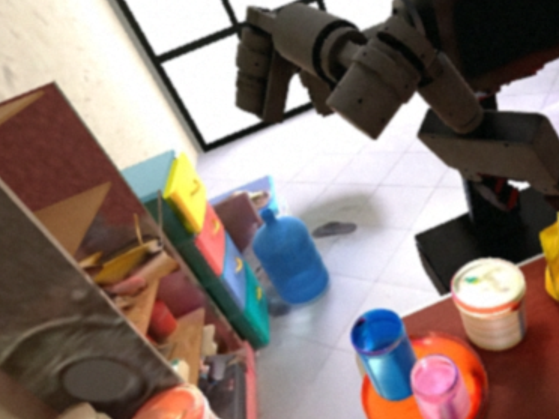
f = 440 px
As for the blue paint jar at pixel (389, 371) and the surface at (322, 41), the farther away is the blue paint jar at pixel (389, 371).
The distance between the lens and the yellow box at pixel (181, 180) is 1744 millimetres.
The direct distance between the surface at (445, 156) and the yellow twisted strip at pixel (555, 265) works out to 357 millimetres.
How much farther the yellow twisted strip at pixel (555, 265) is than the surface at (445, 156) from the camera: 129 millimetres.
